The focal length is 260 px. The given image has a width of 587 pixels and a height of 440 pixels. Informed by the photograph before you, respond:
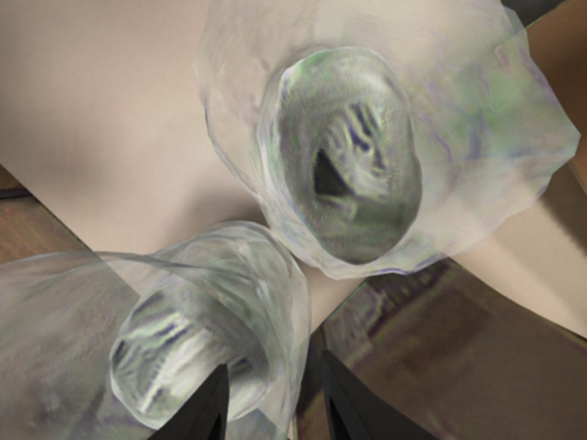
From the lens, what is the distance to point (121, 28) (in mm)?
193

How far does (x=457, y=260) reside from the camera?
264 mm

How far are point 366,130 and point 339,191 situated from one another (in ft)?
0.096

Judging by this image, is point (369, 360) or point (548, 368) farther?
point (369, 360)

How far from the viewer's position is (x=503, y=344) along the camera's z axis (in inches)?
5.31

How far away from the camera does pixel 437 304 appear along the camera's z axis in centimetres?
18.2

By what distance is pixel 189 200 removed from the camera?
229 mm

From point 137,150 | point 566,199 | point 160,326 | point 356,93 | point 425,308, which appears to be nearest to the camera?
point 356,93

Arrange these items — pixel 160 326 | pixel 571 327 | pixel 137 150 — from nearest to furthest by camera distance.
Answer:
1. pixel 160 326
2. pixel 137 150
3. pixel 571 327

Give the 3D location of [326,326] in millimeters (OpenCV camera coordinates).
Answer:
(33, 104, 260)

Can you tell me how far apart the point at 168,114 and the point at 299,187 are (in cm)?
15.9

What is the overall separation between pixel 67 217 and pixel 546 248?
17.92 inches

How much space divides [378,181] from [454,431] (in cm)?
12.6

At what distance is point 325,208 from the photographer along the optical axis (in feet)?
0.393

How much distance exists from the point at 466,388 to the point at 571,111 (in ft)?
0.593

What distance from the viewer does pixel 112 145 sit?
0.698 feet

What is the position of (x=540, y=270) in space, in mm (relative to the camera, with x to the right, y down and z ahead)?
(254, 51, 275)

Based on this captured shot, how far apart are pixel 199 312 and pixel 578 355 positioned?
0.546ft

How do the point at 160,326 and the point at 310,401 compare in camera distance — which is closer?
the point at 160,326

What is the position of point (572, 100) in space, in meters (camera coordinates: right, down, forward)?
(0.174, -0.075, 0.163)

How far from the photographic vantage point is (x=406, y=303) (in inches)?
8.06

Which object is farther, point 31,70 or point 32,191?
point 32,191

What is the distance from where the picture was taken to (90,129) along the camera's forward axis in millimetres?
208
